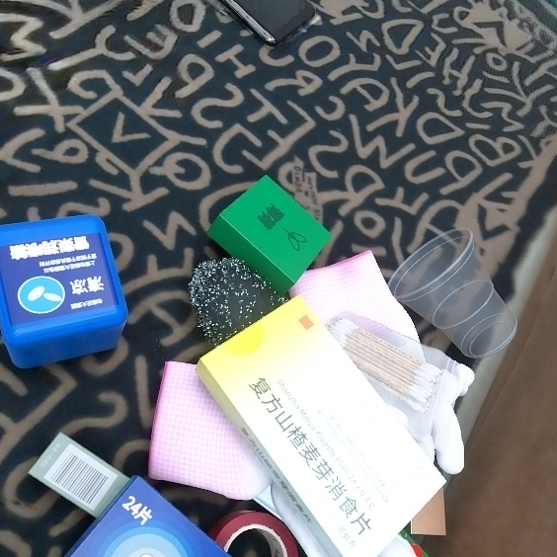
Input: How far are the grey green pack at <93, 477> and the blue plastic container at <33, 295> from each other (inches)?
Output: Just about 3.4in.
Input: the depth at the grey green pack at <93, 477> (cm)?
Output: Around 23.6cm.
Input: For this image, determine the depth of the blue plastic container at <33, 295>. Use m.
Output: It's roughly 0.220m from the lens.
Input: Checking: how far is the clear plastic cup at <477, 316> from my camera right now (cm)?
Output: It's 32.3cm away.
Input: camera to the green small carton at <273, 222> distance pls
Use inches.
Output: About 12.2in.
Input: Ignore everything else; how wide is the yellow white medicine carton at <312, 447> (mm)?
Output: About 67mm, judging by the image.
